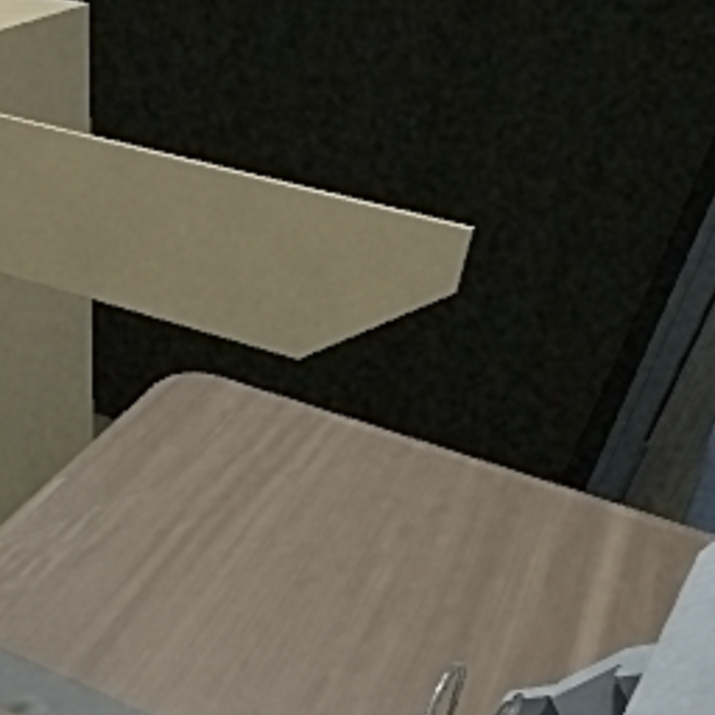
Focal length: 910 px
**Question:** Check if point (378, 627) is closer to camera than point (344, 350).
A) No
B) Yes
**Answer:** B

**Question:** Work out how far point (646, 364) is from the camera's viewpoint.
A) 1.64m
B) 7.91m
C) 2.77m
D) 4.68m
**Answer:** A

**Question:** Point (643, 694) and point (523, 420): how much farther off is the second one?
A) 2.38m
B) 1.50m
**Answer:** B

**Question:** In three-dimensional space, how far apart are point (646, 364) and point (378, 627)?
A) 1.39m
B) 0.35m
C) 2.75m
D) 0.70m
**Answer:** A

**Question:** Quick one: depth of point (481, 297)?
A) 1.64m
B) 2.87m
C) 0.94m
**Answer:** A

